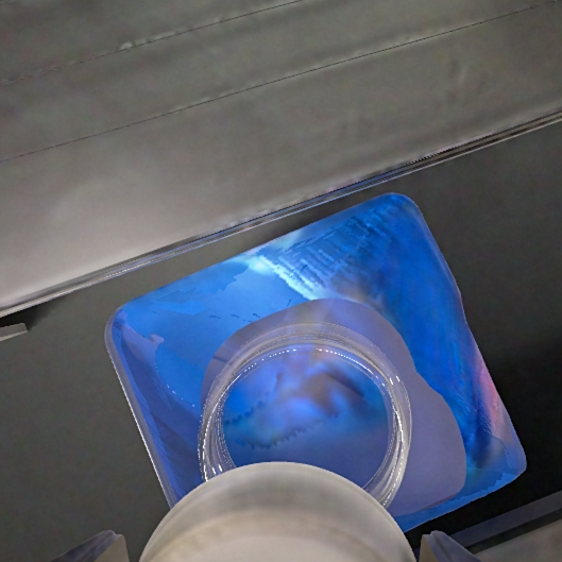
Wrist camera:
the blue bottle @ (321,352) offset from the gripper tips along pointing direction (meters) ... 0.035
